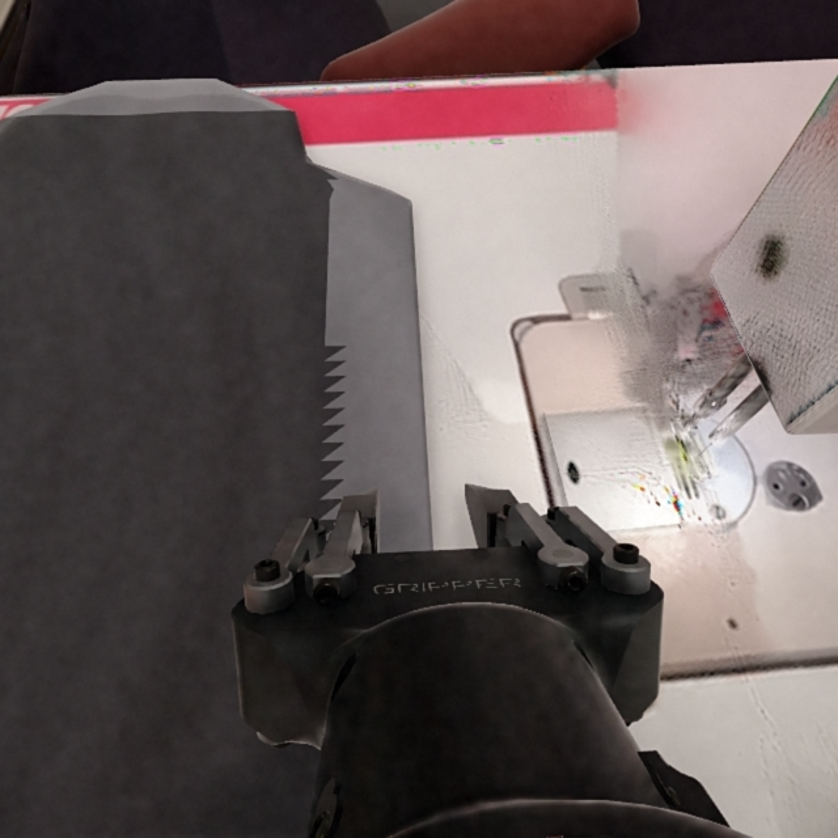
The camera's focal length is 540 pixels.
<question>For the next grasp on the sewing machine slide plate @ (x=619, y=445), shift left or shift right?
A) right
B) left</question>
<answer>A</answer>
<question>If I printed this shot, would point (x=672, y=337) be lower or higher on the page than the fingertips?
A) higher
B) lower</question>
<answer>A</answer>
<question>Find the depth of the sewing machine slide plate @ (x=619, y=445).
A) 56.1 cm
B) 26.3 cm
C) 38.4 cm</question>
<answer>B</answer>
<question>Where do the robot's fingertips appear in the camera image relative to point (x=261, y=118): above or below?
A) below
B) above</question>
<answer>A</answer>
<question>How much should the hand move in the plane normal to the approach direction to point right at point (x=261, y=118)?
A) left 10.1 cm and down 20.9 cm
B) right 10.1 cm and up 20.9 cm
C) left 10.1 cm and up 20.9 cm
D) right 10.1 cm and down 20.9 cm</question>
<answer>C</answer>
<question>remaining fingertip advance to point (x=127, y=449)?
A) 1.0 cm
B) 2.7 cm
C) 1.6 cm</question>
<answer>B</answer>
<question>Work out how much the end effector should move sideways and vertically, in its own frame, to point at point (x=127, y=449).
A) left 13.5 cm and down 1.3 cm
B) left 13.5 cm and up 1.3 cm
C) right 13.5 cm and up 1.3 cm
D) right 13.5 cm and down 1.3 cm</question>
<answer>B</answer>
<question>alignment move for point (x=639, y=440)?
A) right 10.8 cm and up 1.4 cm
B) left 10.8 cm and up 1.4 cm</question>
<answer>A</answer>
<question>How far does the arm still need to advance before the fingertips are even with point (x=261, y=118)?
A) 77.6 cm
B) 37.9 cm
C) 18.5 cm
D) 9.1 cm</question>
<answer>C</answer>
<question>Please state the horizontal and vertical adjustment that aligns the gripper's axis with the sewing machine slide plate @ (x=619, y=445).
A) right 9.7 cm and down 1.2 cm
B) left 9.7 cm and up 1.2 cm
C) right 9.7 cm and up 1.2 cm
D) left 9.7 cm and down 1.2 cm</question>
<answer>C</answer>
